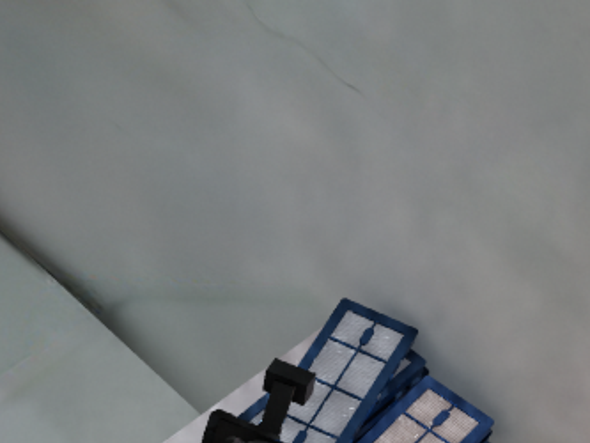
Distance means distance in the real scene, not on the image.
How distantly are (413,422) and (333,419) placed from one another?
83mm

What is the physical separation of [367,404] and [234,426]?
181 mm

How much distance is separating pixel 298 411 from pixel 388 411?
0.092 m

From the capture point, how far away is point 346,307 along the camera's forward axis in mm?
2749

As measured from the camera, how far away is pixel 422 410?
2701mm

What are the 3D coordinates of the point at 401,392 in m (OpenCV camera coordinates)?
(0.107, 0.171, 2.733)

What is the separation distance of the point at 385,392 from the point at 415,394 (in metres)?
0.030

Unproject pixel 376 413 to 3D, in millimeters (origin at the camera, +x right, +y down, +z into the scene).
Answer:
(81, 191, 2716)

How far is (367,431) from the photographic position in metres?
2.726

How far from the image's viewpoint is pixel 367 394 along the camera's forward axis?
268.2cm

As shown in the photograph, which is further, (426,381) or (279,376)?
(426,381)

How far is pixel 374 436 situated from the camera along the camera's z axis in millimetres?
2675

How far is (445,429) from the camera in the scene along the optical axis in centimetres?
268.7

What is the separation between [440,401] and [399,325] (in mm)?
89

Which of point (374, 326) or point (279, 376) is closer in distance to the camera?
point (279, 376)

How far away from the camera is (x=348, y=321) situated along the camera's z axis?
2743 millimetres

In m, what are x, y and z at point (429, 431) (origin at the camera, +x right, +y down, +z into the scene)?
(0.132, 0.206, 2.682)

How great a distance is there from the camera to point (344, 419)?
266.8 cm

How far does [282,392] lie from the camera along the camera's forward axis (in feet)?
8.249

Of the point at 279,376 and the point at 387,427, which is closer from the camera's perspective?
the point at 279,376

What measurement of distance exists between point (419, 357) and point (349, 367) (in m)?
0.077
